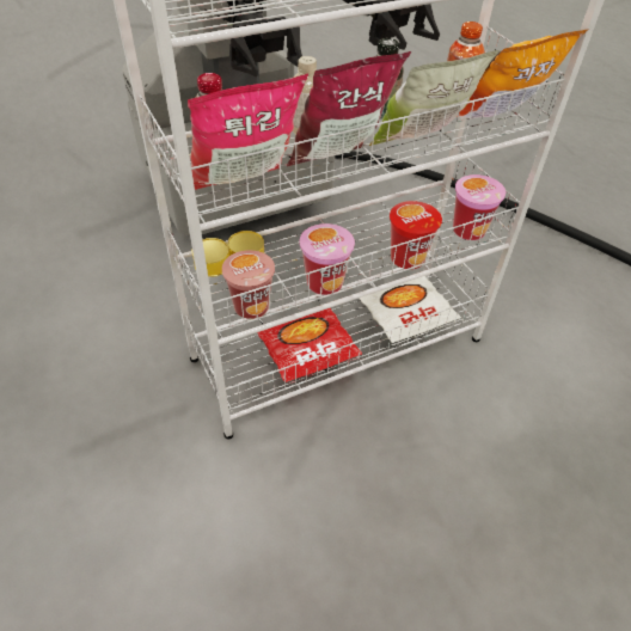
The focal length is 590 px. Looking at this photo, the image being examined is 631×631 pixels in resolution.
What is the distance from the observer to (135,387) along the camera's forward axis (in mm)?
1406

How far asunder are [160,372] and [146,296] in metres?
0.274

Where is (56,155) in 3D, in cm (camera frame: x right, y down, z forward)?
(-90.9, -55.7, 209.3)

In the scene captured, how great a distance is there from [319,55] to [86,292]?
1651mm

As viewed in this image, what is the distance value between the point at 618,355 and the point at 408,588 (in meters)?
0.835

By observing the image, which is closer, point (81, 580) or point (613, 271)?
point (81, 580)

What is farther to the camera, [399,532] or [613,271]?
[613,271]

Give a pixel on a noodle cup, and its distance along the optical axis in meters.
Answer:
(262,268), 1.074 meters

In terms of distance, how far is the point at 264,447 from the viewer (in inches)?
51.15

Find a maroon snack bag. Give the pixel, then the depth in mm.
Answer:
[353, 105], 857 mm

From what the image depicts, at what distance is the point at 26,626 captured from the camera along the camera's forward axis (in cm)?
103.5

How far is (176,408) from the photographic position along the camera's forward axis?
1368 mm

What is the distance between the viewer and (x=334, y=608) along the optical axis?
1.066m

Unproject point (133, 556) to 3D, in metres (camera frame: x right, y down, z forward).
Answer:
(-0.356, 0.471, 1.126)

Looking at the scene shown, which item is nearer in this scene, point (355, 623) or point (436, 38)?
point (355, 623)

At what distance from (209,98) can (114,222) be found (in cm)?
118.4

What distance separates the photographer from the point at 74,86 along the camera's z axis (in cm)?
244.6

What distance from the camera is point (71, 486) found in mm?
1225

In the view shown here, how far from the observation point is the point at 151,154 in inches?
40.94
